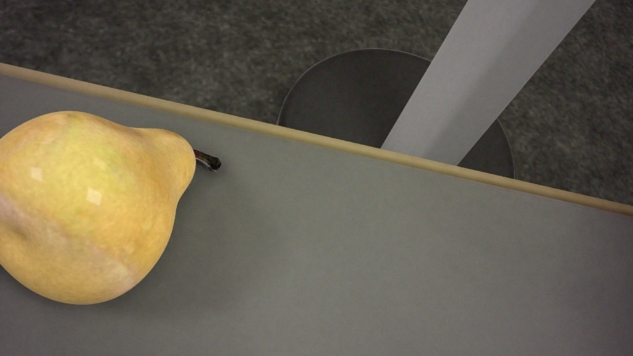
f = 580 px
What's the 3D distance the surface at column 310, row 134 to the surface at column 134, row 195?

4.9 inches

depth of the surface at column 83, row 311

9.1 inches

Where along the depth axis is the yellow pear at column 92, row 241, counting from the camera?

7.2 inches

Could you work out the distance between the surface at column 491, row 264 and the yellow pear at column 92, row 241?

7.3 inches

